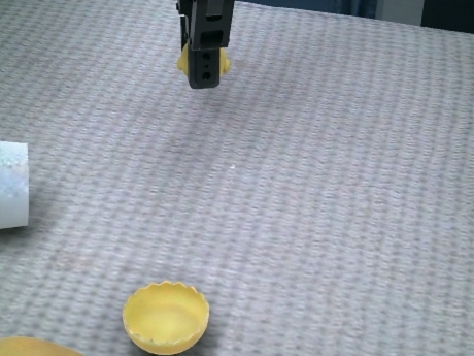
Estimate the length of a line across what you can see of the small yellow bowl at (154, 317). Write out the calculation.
Real size ≈ 4.8 cm
Edge pixels: (122, 317), (209, 317)
Size in pixels = 209 - 122 = 87 px
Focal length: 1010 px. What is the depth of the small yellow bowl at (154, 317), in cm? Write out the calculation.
Depth = focal length × real size / size in pixels = 1010 × 4.8 / 87 = 55.7 cm
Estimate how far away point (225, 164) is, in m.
0.708
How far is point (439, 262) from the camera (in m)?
0.633
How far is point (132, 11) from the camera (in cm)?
88.4
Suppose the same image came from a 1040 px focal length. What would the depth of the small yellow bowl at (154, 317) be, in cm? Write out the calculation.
Depth = focal length × real size / size in pixels = 1040 × 4.8 / 87 = 57.4 cm
